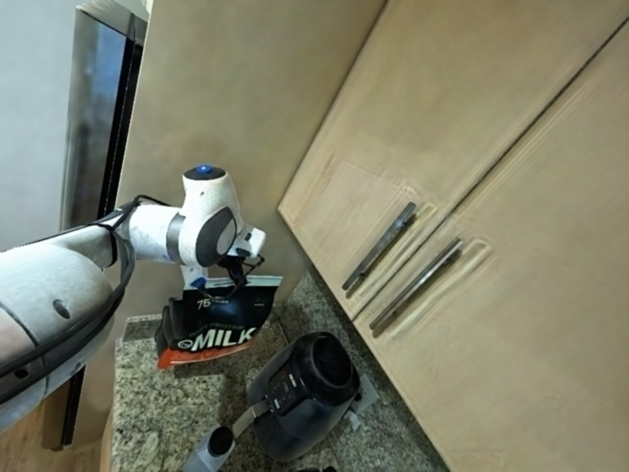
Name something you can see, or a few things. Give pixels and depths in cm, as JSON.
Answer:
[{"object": "cabinet door", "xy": [424, 92], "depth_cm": 42.0}, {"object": "socket", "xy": [369, 397], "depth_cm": 75.0}, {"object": "fridge", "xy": [110, 55], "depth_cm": 38.7}, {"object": "air fryer", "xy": [317, 362], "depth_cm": 67.4}, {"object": "container", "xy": [219, 437], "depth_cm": 56.6}, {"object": "whey protein bag", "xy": [213, 324], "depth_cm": 67.3}]

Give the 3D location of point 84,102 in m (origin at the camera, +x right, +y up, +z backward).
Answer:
(-0.398, 0.232, -0.409)

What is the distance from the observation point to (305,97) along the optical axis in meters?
0.55

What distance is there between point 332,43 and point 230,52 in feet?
0.72

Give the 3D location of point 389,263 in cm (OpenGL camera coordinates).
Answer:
(13.8, -5.0, -43.4)

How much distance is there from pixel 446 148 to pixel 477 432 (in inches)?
16.07

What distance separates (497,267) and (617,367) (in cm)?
13.4

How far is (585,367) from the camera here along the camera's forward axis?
0.25 metres

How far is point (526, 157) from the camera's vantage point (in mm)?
309

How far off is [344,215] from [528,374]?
1.233 feet

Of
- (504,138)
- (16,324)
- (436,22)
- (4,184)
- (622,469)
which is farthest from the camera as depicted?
(4,184)

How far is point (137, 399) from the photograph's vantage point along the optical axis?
0.67m

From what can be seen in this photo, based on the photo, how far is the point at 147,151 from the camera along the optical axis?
474 mm

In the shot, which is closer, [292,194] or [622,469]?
[622,469]

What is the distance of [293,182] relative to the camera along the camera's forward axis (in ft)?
2.24

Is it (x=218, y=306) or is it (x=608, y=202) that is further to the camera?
(x=218, y=306)

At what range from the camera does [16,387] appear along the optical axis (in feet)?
0.42

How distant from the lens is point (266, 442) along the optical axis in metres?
0.69
